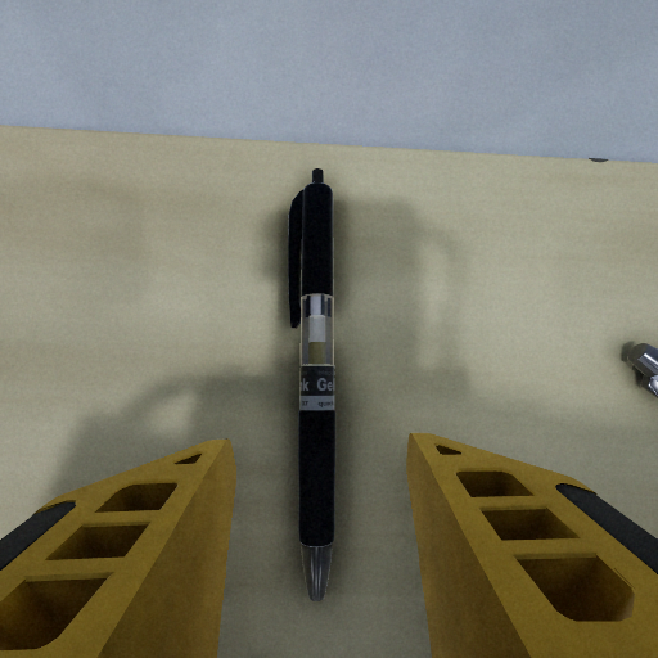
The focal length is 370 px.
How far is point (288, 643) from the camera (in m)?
0.122
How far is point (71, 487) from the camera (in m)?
0.128
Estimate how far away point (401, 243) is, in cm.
14.5
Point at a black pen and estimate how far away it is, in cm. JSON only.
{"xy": [318, 356], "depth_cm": 12.5}
